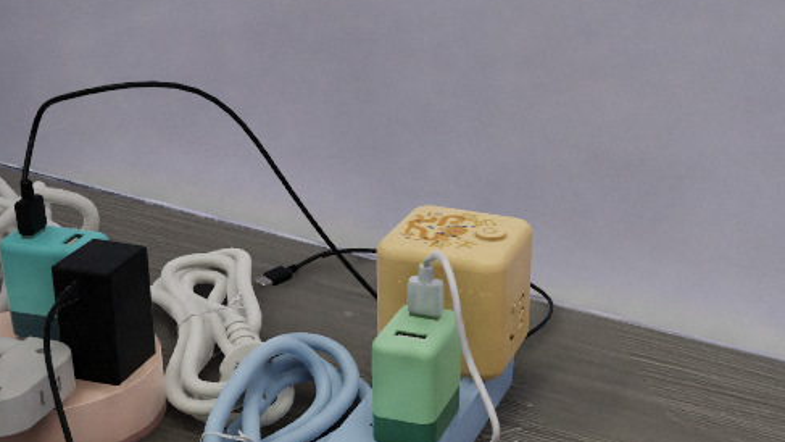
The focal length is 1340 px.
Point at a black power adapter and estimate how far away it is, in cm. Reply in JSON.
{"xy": [110, 328], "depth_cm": 54.5}
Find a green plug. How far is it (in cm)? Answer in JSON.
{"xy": [418, 337], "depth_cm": 51.9}
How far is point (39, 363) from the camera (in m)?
0.53
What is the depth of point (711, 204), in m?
0.72
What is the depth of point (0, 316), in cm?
60.8
